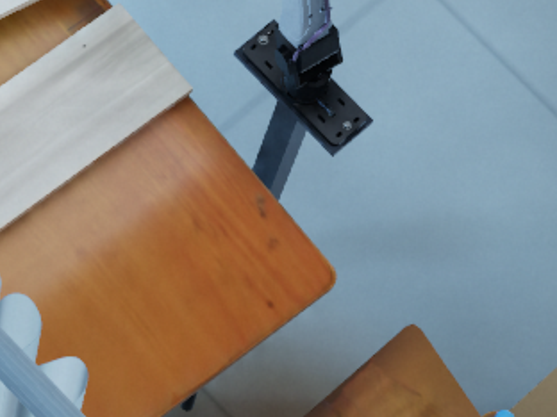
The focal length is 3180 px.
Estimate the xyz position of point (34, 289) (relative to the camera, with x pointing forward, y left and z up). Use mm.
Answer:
(4441, 341, -114)

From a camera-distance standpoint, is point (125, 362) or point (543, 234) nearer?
point (125, 362)

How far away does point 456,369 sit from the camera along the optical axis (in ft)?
17.287

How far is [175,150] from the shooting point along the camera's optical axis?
454.6 centimetres

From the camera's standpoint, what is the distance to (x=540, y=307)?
5.330 metres

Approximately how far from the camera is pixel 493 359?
17.338 ft

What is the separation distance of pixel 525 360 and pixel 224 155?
0.942 m

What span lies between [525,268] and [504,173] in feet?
0.568

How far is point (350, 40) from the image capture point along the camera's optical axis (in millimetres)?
5467

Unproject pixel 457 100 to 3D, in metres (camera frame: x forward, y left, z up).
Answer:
(5.451, -0.307, 0.185)

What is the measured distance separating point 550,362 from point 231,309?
0.975 m

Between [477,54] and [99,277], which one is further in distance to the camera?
[477,54]

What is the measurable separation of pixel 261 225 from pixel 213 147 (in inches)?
5.32

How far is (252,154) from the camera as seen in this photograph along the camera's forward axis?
5365mm

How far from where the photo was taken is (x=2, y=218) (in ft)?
14.601

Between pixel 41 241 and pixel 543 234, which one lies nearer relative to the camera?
pixel 41 241

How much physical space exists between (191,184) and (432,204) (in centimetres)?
92.5

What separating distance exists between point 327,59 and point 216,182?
23.6cm

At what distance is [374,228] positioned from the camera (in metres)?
5.343

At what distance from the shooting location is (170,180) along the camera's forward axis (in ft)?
14.859

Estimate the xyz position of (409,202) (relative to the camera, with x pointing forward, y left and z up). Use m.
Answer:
(5.370, -0.221, 0.011)
